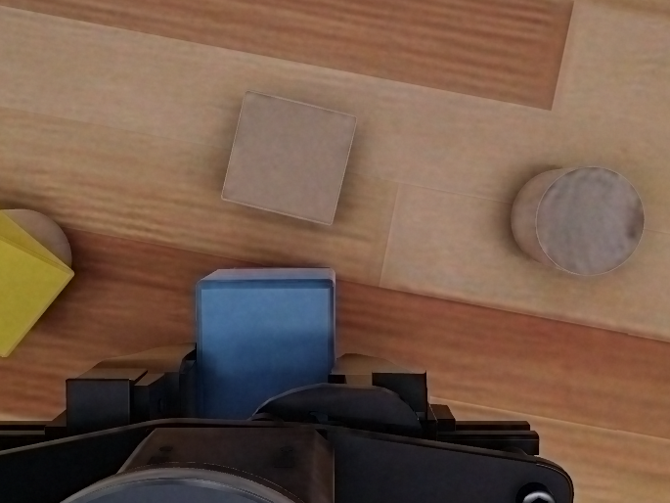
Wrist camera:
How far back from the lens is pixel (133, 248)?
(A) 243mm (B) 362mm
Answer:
A
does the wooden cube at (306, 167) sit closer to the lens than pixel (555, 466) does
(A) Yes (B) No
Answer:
B
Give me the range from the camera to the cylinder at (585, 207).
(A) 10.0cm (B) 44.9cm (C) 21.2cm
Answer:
C
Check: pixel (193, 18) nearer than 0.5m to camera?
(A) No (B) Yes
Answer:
B
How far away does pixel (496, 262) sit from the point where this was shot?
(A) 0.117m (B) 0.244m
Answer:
B
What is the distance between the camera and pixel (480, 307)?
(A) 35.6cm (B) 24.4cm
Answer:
B
